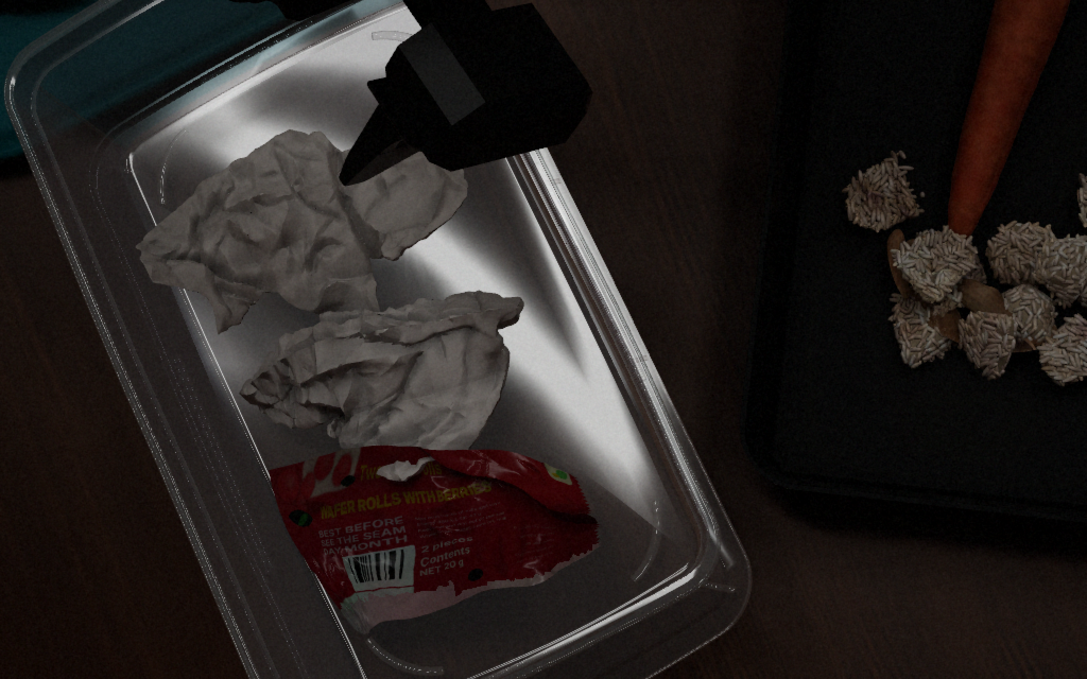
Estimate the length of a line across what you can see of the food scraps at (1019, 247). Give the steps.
True span ≈ 2.6 cm
Edge pixels: (1013, 285), (1024, 224)
Apparent span = √((1024 − 1013)² + (285 − 224)²) = 62 px
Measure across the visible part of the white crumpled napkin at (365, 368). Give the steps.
True span ≈ 10.4 cm
Edge pixels: (260, 367), (508, 370)
Apparent span = √((508 − 260)² + (370 − 367)²) = 248 px
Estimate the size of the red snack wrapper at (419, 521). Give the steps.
True span ≈ 12.2 cm
Edge pixels: (302, 556), (574, 476)
Apparent span = √((574 − 302)² + (556 − 476)²) = 284 px
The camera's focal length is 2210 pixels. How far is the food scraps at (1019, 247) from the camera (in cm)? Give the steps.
Distance from the camera = focal length × true span / apparent span = 2210 × 2.6 / 62 = 92.7 cm
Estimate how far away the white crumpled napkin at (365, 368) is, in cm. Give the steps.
Distance from the camera = focal length × true span / apparent span = 2210 × 10.4 / 248 = 92.7 cm
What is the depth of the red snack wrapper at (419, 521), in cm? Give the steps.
Distance from the camera = focal length × true span / apparent span = 2210 × 12.2 / 284 = 94.9 cm
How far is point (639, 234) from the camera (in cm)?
95.3
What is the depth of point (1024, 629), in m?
0.897
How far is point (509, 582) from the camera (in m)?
0.872
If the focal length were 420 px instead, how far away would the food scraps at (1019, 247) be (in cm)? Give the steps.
Distance from the camera = focal length × true span / apparent span = 420 × 2.6 / 62 = 17.6 cm
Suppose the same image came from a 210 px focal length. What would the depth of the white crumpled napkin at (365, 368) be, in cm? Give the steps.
Distance from the camera = focal length × true span / apparent span = 210 × 10.4 / 248 = 8.8 cm
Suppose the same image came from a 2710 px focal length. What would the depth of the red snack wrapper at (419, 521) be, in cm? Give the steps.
Distance from the camera = focal length × true span / apparent span = 2710 × 12.2 / 284 = 116.4 cm
